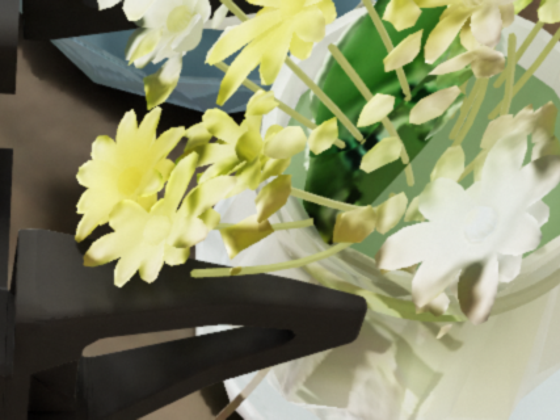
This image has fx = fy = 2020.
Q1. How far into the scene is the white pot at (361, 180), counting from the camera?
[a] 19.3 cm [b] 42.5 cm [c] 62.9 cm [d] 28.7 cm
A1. b

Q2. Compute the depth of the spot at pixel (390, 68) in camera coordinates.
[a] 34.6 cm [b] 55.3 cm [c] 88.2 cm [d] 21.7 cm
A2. a

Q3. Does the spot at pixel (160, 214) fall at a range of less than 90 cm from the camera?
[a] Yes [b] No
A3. a

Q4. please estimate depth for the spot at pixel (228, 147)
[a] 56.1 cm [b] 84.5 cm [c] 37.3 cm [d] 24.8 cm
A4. c

